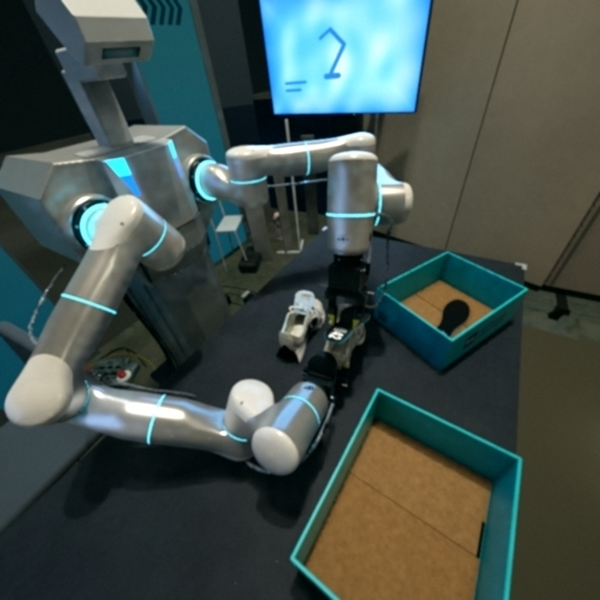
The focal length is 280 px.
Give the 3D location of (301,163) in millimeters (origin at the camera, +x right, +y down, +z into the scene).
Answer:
(6, -449, 914)

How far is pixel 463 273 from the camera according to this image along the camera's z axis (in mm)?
1062

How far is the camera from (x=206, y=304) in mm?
1234

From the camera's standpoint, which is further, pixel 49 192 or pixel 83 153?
pixel 83 153

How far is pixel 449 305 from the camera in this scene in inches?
40.93

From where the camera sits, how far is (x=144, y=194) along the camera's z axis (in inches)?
33.08

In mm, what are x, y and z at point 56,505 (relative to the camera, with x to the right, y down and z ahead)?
(-595, 503, 678)

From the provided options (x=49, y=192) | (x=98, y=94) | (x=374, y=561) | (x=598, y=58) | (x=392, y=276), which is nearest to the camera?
(x=374, y=561)

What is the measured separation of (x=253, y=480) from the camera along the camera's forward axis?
0.679 meters

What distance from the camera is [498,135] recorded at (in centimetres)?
180.4

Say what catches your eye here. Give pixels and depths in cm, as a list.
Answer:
- teal shoebox [429,286]: 114.7 cm

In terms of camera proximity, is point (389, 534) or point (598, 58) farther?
point (598, 58)

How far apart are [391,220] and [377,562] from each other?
27.67 inches

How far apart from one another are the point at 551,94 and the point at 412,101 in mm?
734

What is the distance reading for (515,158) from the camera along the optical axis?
1.801 meters

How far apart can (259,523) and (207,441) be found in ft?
0.721

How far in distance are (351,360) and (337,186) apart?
1.878ft

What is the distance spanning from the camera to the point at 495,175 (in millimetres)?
1923
